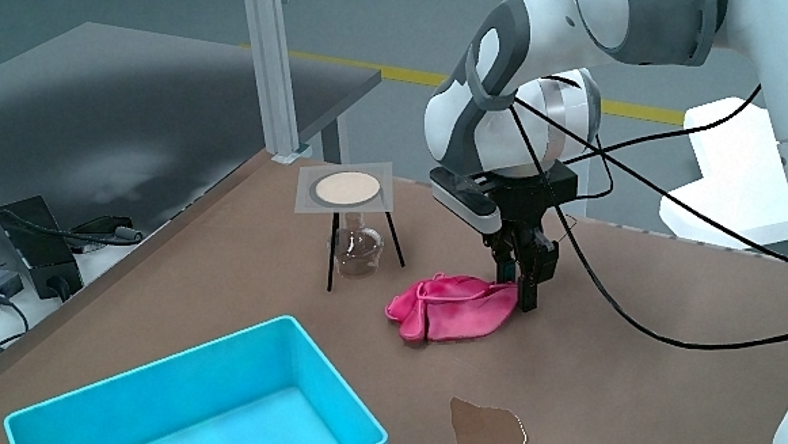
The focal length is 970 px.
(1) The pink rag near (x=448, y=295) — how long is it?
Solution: 0.16 metres
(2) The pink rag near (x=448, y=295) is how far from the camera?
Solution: 1.22 metres
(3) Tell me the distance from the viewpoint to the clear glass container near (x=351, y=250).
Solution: 1.28 metres
